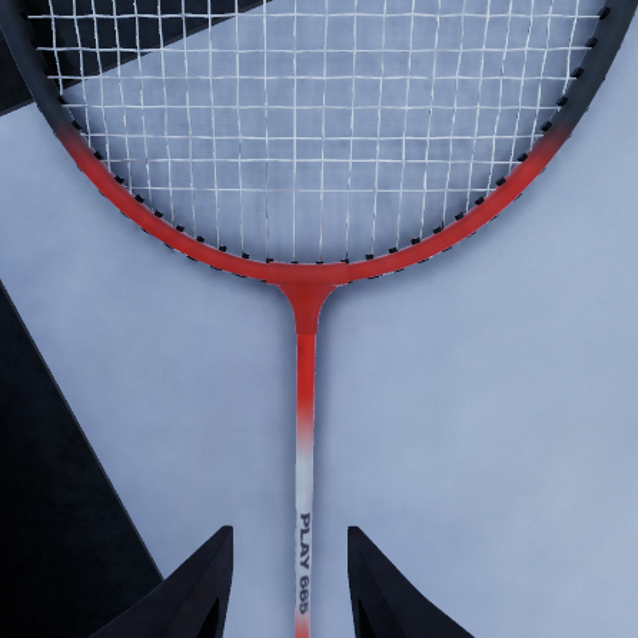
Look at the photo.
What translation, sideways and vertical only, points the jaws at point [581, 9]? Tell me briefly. You'd go 9.4 centimeters to the right and 16.5 centimeters up.
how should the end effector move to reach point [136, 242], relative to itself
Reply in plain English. 6.0 centimeters to the left, 9.2 centimeters up and 3.1 centimeters forward in the hand's frame.
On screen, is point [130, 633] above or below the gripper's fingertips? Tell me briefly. In the photo, point [130, 633] is below the gripper's fingertips.
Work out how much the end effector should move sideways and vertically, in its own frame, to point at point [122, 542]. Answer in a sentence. The gripper should go 8.2 centimeters to the left and 4.7 centimeters down.
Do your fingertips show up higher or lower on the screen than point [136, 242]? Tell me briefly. The fingertips are lower in the frame.
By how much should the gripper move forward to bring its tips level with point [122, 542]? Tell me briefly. Close to 5.6 centimeters.
